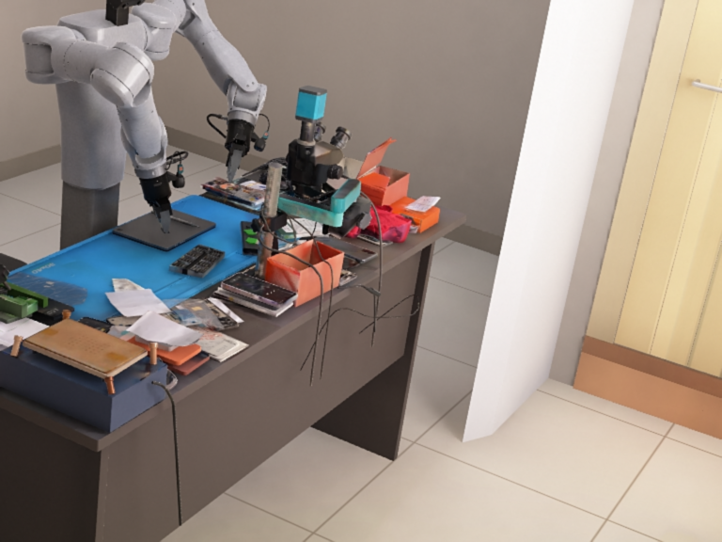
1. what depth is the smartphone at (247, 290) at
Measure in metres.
2.80 metres
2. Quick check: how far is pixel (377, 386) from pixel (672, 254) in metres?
1.12 metres
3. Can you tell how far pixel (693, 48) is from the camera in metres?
3.85 metres
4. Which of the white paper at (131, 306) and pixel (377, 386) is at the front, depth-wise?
The white paper at (131, 306)
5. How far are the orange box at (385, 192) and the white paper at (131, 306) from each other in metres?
0.95 metres
